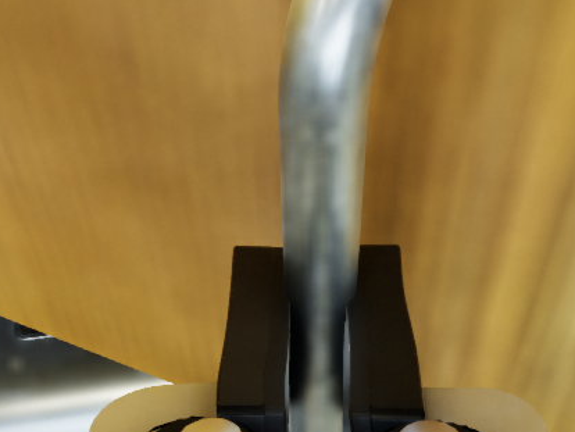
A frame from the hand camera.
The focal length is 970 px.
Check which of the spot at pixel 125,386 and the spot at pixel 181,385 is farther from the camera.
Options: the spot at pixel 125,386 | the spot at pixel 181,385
the spot at pixel 125,386

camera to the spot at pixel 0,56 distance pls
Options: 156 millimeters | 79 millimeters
156 millimeters

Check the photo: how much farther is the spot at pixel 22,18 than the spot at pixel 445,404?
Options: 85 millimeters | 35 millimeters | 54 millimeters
54 millimeters

